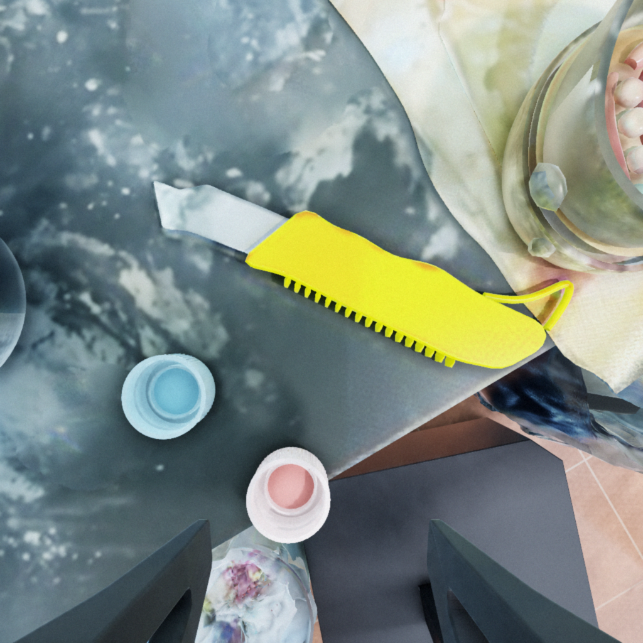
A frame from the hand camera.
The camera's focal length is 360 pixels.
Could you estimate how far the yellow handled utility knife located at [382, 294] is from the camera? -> Close to 14.1 cm.
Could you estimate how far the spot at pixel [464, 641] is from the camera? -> Close to 7.4 cm.
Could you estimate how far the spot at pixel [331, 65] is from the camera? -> Close to 15.6 cm.
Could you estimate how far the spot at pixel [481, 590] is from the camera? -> Close to 6.4 cm.
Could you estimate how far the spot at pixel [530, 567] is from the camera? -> Close to 80.0 cm.
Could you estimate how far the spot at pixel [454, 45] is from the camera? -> Close to 15.5 cm.
